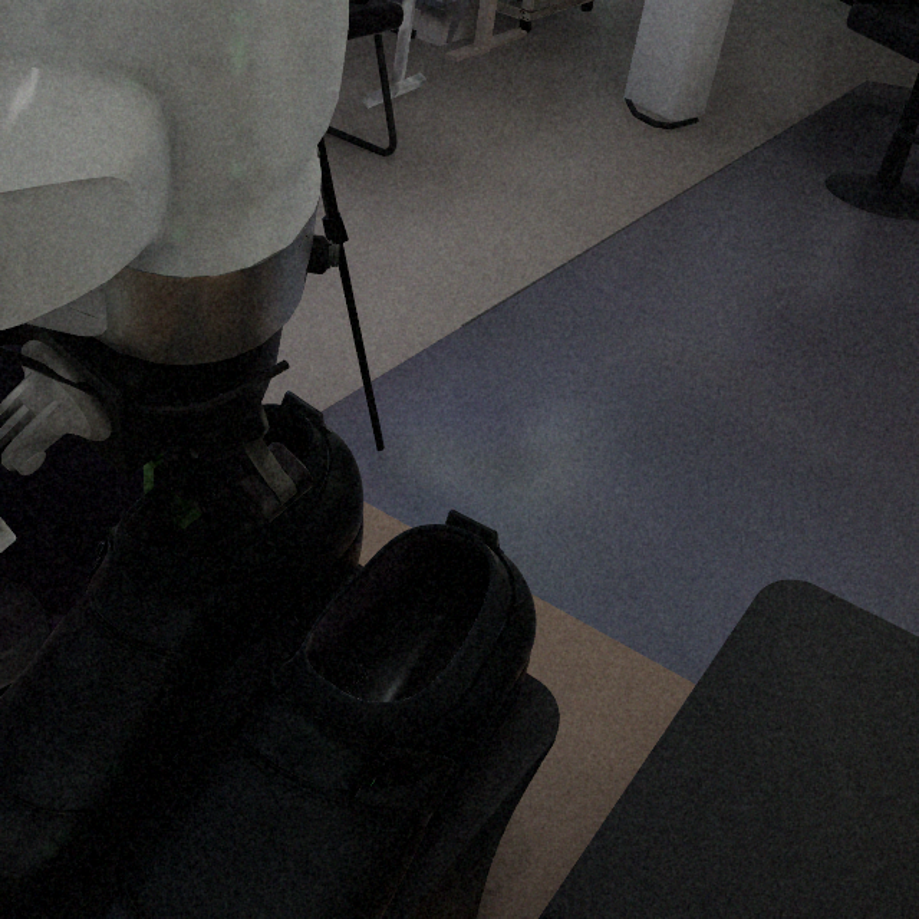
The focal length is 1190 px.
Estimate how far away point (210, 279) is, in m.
0.36
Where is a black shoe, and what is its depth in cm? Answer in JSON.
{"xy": [430, 646], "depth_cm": 54.9}
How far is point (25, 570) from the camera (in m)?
0.94
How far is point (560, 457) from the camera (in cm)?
250.4
